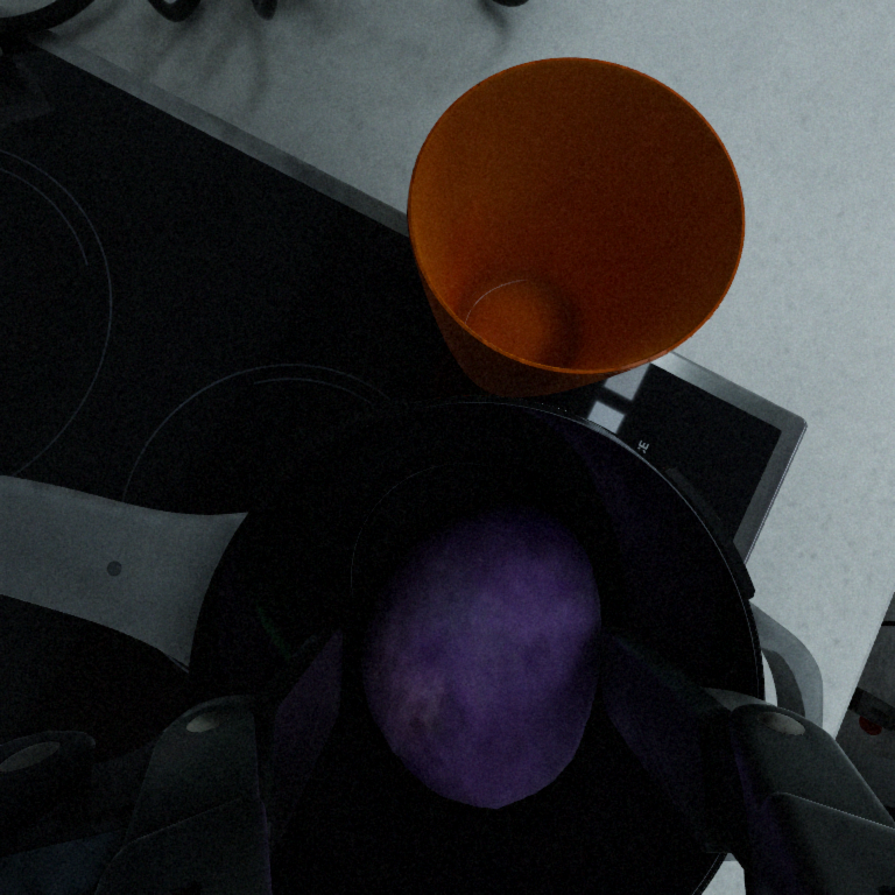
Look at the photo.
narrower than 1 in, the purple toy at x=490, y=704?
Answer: nope
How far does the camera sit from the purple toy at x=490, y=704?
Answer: around 8.0 cm
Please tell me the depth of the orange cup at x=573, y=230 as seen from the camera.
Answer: around 12.3 cm
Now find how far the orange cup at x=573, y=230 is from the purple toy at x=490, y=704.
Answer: around 14.8 cm
